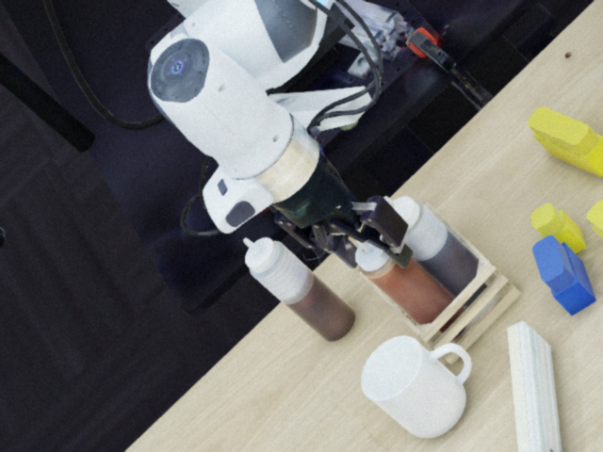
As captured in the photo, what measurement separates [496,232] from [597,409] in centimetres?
31.1

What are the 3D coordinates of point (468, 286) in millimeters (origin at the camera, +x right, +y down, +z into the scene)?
(177, 64, 2399)

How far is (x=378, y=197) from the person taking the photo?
7.521 ft

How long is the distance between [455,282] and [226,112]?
0.386m

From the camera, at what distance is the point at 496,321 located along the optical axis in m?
2.434

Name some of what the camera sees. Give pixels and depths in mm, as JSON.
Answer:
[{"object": "white power strip", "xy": [522, 346], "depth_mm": 2315}, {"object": "white mug", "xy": [416, 399], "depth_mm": 2339}, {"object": "sauce bottle", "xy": [328, 319], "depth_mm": 2549}, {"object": "small blue toy block", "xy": [562, 269], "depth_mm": 2328}, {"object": "yellow toy block", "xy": [570, 139], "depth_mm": 2435}]

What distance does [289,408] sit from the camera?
2560 mm

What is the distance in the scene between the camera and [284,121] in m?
2.233

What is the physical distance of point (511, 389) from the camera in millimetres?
2362

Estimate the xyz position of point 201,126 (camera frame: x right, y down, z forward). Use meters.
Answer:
(-0.097, -0.096, 2.183)

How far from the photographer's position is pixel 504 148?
2.586m

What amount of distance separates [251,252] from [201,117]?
0.360m

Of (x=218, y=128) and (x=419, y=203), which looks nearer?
(x=218, y=128)

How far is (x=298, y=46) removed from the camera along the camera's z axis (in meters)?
2.258

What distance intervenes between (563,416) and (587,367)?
0.058m

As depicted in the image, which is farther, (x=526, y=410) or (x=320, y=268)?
(x=320, y=268)

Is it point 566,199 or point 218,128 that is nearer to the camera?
point 218,128

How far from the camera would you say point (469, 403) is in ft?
7.835
